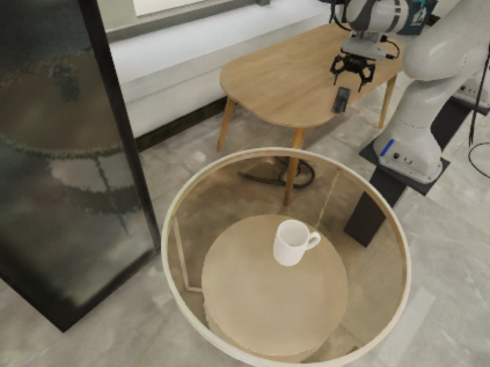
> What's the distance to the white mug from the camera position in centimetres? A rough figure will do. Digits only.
67
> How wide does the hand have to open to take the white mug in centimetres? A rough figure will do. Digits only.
10
